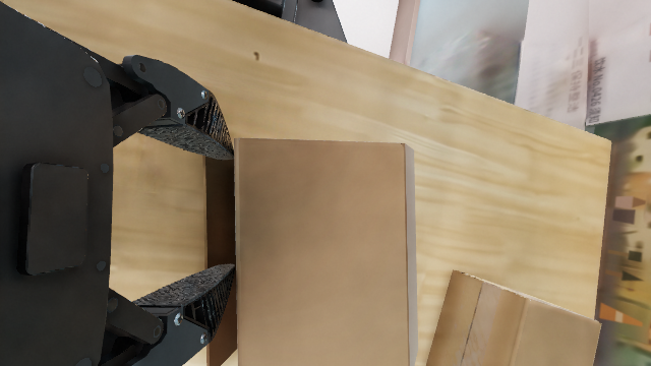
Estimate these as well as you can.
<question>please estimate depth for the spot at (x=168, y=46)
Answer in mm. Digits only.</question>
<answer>238</answer>
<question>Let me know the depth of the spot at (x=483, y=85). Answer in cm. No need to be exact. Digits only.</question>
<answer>68</answer>
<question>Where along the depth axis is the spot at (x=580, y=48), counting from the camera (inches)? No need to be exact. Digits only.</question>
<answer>19</answer>
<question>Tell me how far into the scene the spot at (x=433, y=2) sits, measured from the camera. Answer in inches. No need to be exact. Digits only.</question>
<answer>37</answer>
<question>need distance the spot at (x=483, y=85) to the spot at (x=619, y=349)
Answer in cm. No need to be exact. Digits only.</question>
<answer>55</answer>
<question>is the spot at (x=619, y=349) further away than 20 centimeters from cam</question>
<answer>yep</answer>
